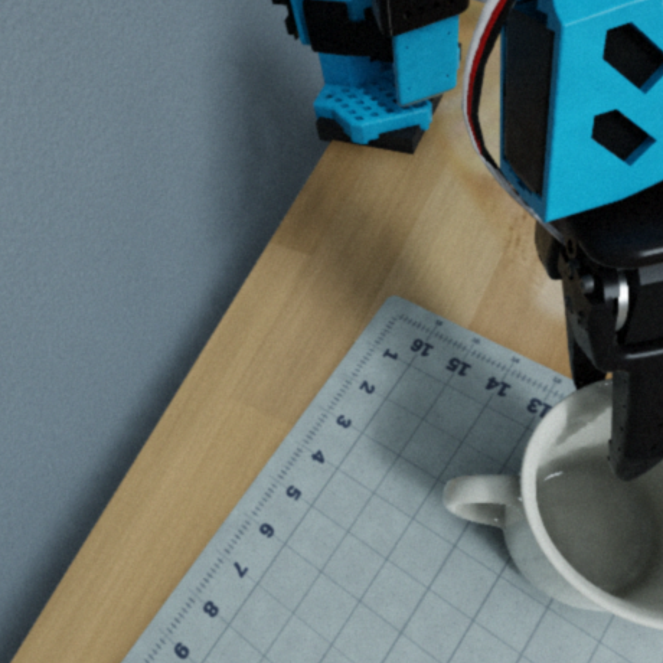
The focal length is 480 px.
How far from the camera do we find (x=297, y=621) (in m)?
0.228

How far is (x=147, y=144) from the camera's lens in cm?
44.0

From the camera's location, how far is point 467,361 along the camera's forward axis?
28.4cm

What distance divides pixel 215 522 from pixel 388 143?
0.957 feet

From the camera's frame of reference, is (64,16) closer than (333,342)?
No

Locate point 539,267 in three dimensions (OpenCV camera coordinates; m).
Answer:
(0.130, -0.036, 0.310)

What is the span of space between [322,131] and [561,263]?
304mm

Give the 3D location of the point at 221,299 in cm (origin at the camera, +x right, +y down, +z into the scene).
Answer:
(-12.9, -3.1, 58.7)

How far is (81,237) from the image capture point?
0.411 meters

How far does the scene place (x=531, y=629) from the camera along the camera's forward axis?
8.14 inches

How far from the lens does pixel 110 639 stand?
245 millimetres

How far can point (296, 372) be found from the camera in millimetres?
307

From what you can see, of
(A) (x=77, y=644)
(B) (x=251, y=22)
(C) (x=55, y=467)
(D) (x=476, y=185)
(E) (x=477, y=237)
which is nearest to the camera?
(A) (x=77, y=644)

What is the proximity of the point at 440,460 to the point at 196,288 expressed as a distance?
37.2 centimetres

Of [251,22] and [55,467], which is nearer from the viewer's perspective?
[55,467]

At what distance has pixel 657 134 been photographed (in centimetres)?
10.6

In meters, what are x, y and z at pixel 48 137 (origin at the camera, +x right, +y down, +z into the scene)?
(-0.196, -0.129, 0.369)

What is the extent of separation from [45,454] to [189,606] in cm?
27.1

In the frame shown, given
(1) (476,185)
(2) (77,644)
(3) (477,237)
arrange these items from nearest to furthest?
(2) (77,644) < (3) (477,237) < (1) (476,185)

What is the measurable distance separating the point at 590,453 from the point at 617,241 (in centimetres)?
14.8

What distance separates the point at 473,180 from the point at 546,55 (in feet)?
0.877

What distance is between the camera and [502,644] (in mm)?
206

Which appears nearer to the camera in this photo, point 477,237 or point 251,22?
point 477,237
